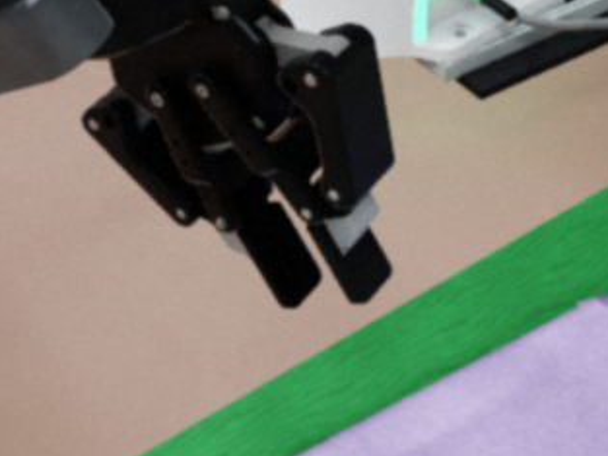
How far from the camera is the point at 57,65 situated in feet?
1.41

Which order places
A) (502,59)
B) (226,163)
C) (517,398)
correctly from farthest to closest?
(502,59) > (517,398) > (226,163)

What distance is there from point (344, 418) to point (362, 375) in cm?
2.6

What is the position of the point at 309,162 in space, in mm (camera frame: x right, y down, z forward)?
(2, -23, 529)

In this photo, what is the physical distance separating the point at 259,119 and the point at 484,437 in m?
0.18

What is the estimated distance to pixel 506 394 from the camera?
640mm

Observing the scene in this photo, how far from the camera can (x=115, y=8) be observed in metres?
0.49

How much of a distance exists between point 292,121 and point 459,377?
16.9 cm

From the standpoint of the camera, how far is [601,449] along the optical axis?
612mm

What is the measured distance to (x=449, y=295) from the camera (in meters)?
0.70

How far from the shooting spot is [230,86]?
516 mm

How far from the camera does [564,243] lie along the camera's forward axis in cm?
72.4

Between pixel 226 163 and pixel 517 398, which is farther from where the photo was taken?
pixel 517 398

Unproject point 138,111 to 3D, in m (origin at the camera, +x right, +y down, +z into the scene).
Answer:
(-0.062, -0.044, 0.569)

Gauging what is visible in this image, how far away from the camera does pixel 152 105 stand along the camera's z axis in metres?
0.54

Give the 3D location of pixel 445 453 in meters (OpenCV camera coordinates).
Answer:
(0.058, 0.092, 0.619)

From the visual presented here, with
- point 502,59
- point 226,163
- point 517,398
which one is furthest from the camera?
point 502,59

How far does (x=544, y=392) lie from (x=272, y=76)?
0.21 meters

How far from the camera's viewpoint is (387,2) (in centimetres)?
97.9

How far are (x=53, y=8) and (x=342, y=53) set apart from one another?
4.10 inches

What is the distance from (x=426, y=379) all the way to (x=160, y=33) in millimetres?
238
